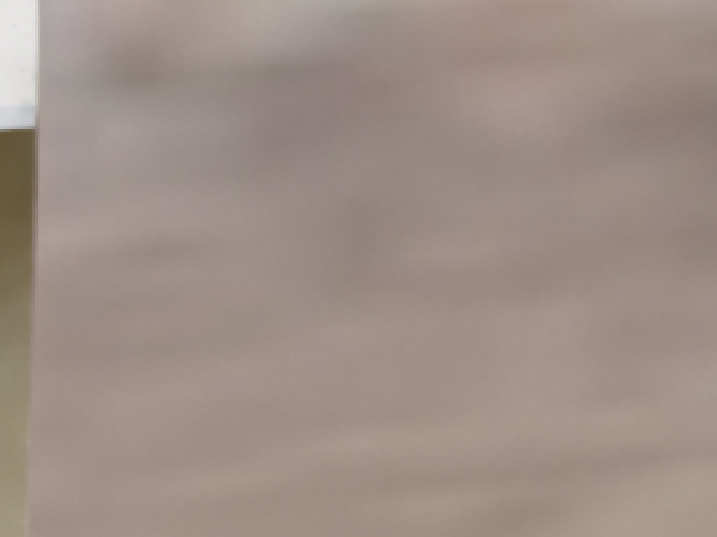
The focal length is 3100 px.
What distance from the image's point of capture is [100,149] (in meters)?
1.114

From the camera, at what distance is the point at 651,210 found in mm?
1212

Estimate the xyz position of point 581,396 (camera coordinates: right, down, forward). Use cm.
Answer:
(8.8, 5.0, 123.0)

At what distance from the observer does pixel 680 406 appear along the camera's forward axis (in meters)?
1.250

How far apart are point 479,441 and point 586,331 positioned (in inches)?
2.37

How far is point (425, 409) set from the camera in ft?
3.953

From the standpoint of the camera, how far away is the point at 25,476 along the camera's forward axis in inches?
45.87

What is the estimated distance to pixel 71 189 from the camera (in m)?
1.115

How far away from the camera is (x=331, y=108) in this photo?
1.143m

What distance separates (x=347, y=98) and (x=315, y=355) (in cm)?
10.2

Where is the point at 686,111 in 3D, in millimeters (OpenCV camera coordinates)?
(126, -60, 1202)

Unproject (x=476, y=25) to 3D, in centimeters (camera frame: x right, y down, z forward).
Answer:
(4.4, -9.0, 115.4)

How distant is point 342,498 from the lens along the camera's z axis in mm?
1205

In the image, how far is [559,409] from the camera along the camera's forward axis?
1229 mm
